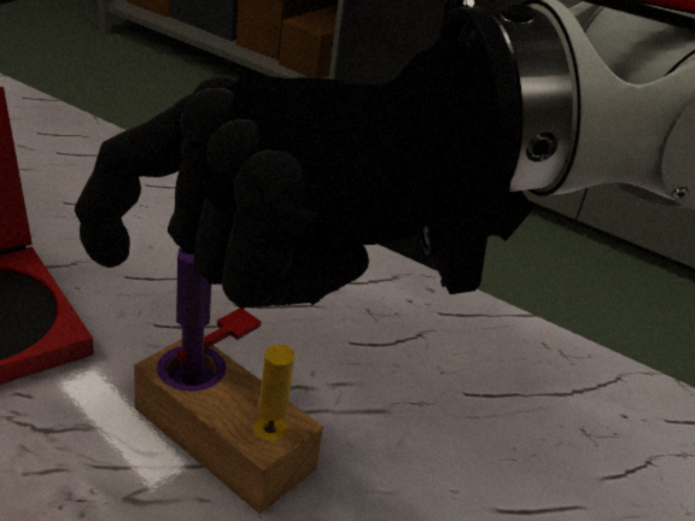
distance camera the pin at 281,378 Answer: 51.1 centimetres
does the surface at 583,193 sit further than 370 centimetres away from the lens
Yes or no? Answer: no
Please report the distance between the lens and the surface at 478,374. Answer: 69.1 centimetres
